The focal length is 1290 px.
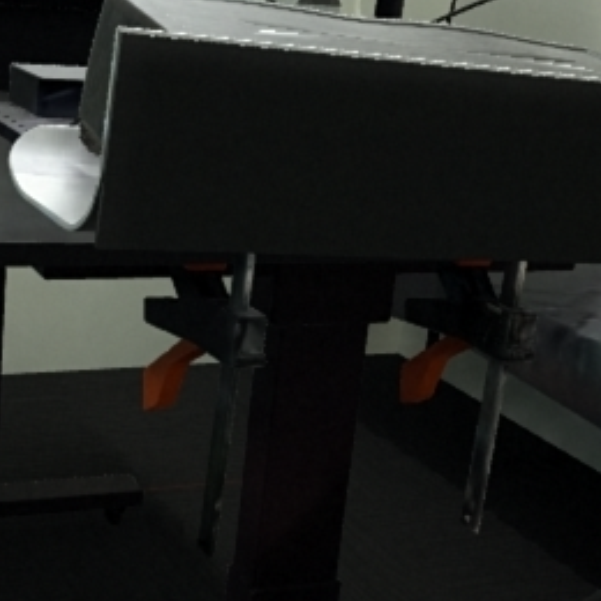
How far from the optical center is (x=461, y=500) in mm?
2425

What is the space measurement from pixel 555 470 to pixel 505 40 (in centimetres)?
242.0

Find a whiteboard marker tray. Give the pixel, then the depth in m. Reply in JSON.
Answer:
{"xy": [569, 144], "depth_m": 0.254}

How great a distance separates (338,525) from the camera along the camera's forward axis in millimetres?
1019

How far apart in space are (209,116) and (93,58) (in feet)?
0.149

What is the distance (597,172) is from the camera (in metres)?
0.260

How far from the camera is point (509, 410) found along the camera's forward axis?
2.894 metres

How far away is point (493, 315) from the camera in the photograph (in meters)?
0.911

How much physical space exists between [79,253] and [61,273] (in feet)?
0.311

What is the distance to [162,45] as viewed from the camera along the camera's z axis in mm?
208

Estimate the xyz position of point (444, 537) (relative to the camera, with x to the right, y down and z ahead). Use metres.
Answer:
(0.248, 0.411, 2.260)

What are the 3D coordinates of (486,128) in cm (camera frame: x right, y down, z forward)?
(3.4, -3.2, 24.4)

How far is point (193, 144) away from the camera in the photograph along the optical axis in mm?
216

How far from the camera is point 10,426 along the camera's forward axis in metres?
2.484
